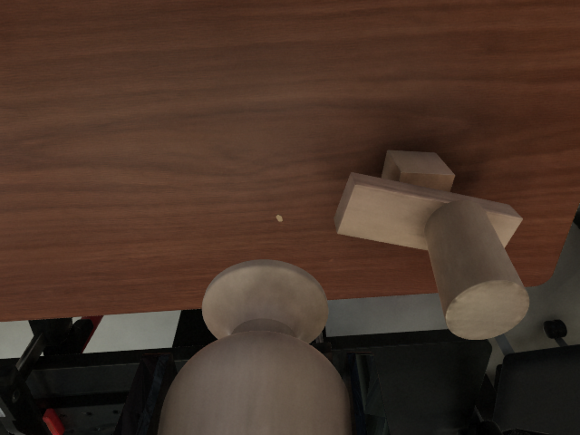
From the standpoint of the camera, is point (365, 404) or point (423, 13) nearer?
point (365, 404)

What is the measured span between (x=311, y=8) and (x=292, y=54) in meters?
0.022

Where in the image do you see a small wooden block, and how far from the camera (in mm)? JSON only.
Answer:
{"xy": [397, 161], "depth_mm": 215}

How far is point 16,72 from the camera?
0.659ft

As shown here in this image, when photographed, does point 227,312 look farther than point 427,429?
No

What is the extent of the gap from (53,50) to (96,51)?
0.020m

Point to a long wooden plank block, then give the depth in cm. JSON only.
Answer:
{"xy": [361, 209], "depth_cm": 19.8}

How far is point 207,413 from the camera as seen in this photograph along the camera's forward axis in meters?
0.082

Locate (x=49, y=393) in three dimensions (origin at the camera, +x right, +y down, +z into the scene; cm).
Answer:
(-22.8, 16.7, 38.5)

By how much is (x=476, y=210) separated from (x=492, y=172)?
0.065 m

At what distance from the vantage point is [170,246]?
26.0 centimetres

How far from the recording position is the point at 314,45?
0.199 m

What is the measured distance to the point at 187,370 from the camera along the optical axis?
0.095 m

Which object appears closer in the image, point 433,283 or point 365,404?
point 365,404

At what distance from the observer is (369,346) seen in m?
0.368

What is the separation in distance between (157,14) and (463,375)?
15.56 inches

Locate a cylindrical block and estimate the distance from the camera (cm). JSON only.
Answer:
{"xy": [475, 269], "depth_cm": 15.2}

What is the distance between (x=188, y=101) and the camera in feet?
0.694

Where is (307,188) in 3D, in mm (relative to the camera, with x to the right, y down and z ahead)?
(10, -17, 241)

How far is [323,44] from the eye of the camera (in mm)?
199
